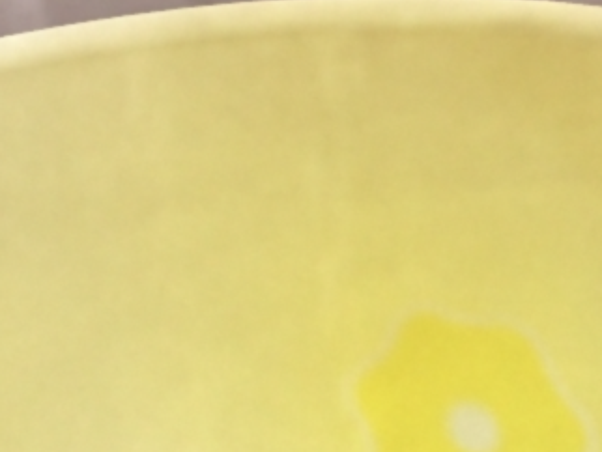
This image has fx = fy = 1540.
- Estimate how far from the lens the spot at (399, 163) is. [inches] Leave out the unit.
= 4.1
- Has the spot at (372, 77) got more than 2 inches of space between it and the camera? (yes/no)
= Yes
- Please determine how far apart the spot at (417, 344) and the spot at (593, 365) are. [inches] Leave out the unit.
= 0.5
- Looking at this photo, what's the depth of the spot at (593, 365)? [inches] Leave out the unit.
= 4.0
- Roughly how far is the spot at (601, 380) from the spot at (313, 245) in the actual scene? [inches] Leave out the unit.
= 0.8
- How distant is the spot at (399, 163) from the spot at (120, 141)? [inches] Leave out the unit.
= 0.7
